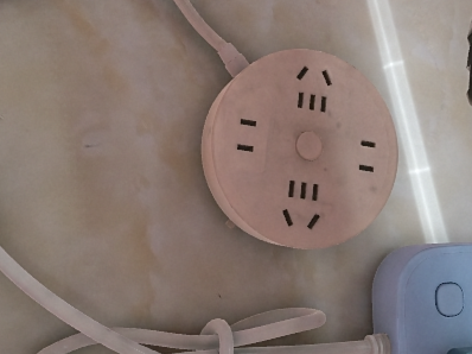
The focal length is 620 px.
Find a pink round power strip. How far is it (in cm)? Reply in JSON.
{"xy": [289, 136], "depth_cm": 31.3}
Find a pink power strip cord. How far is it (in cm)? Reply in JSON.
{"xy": [218, 43], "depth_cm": 32.5}
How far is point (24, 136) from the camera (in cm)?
30.6
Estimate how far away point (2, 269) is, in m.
0.26
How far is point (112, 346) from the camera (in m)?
0.25
